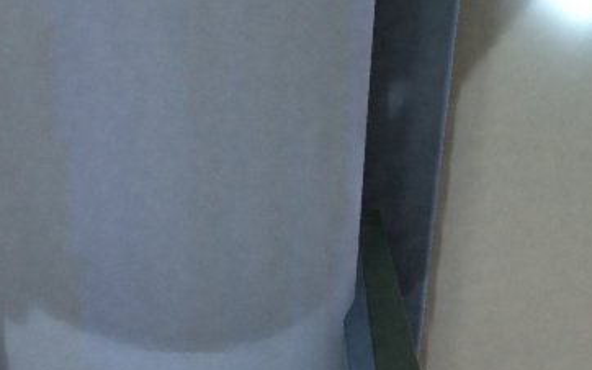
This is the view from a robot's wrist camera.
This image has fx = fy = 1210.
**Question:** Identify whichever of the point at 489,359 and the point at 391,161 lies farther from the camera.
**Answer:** the point at 489,359

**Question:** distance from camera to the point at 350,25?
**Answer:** 122 mm

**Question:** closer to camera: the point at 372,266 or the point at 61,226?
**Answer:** the point at 61,226

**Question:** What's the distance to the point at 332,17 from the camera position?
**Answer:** 119 mm

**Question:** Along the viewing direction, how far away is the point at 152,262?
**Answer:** 131 mm

